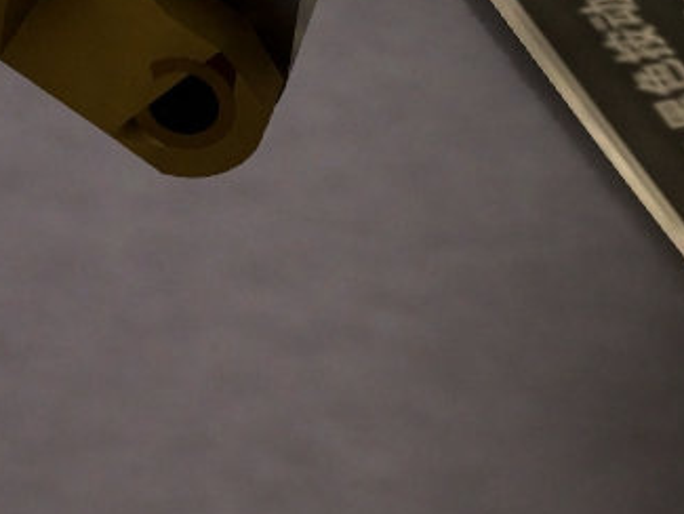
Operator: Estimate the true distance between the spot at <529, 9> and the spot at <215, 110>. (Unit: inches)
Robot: 5.5 in
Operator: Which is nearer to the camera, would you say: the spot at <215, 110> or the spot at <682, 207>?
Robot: The spot at <215, 110>
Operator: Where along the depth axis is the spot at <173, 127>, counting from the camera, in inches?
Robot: 16.1 in
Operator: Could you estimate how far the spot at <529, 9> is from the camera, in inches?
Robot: 21.6 in
